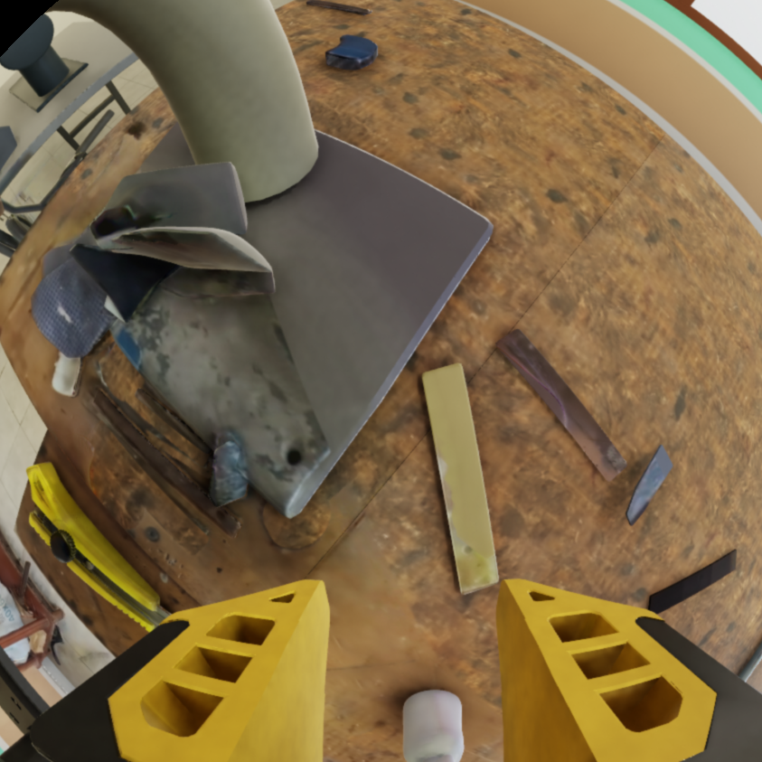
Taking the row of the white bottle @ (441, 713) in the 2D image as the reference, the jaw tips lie above it.
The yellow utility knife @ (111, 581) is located 199 millimeters from the end effector's fingertips.
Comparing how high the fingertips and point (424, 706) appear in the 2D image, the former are higher.
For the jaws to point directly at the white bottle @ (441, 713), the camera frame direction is down.
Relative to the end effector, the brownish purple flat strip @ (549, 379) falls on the right.
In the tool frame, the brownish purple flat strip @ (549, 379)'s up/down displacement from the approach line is 23 millimeters up.
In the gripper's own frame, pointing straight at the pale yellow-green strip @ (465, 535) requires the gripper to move down.
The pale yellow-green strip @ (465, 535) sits 86 millimeters from the gripper's fingertips.
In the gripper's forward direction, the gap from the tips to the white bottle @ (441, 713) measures 17 millimeters.
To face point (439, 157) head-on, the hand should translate 15 millimeters right and 138 millimeters up.
